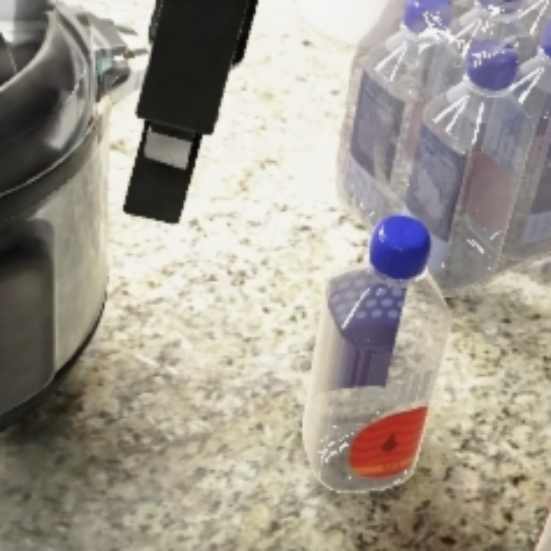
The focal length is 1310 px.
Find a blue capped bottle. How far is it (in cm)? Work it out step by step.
Position in the image: (349, 396)
Edges: (312, 365), (436, 385)
Size in the image = √((436 − 312)² + (385 − 365)²) = 126 px
Physical size ≈ 7.1 cm
Distance = focal length × physical size / size in the image = 1310 × 7.1 / 126 = 73.8 cm
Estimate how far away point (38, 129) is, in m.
0.637
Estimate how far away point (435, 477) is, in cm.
77.9
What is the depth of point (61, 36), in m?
0.676
